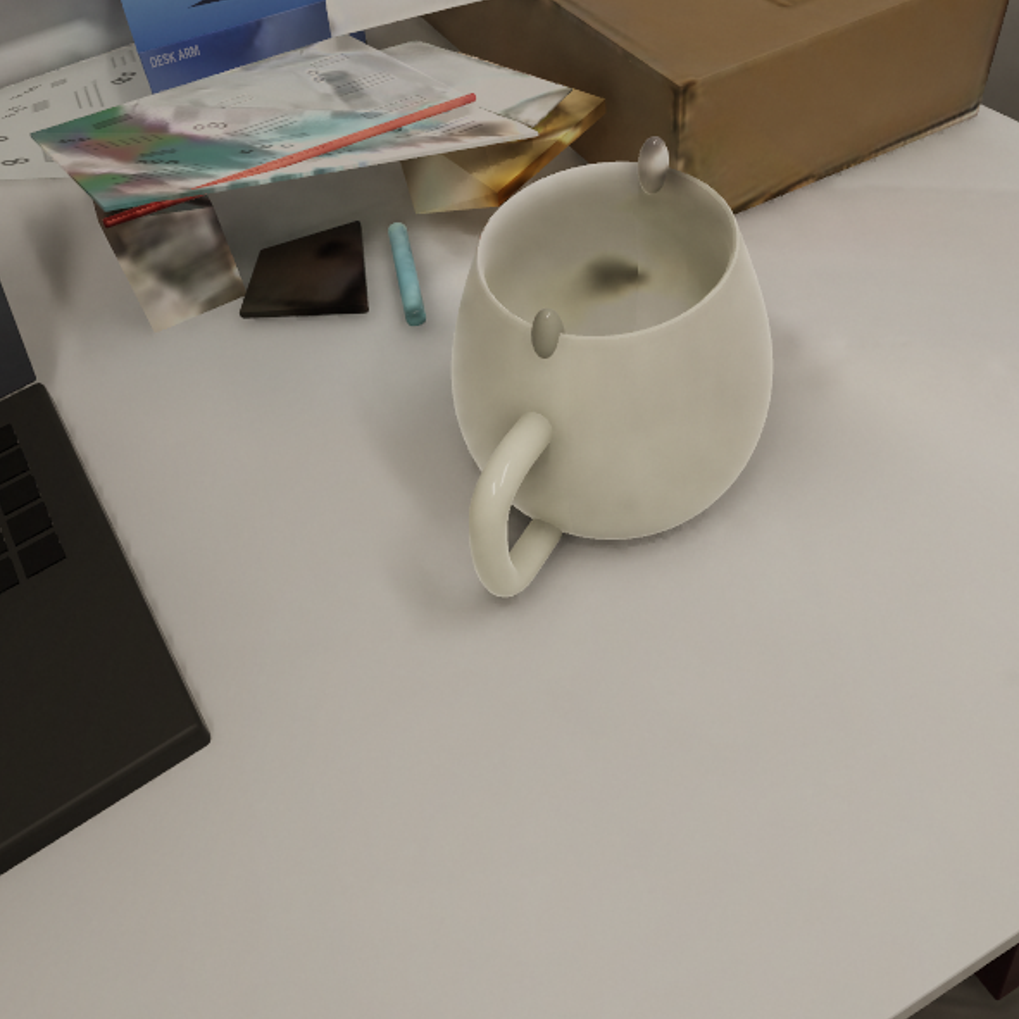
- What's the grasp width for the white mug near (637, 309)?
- Just about 0.110 meters.
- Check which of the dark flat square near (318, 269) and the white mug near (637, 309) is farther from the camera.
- The dark flat square sits farther back.
